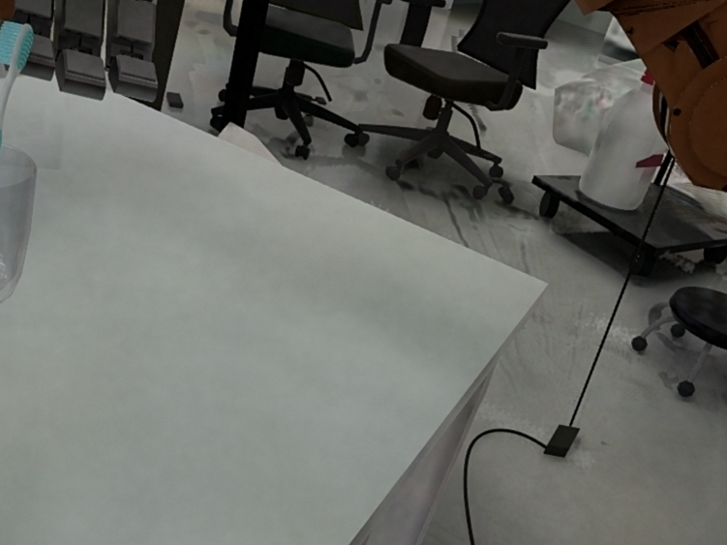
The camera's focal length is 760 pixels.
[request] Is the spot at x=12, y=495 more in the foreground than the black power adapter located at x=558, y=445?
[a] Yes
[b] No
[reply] [a] Yes
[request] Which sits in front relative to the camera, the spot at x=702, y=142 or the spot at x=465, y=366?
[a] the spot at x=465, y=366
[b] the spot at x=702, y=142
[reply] [b] the spot at x=702, y=142
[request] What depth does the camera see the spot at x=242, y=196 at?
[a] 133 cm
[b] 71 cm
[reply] [b] 71 cm
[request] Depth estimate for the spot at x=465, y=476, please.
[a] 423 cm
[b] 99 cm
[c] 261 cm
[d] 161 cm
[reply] [d] 161 cm
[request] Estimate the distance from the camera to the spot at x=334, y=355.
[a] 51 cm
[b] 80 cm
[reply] [a] 51 cm
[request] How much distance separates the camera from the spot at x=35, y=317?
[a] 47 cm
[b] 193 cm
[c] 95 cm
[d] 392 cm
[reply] [a] 47 cm
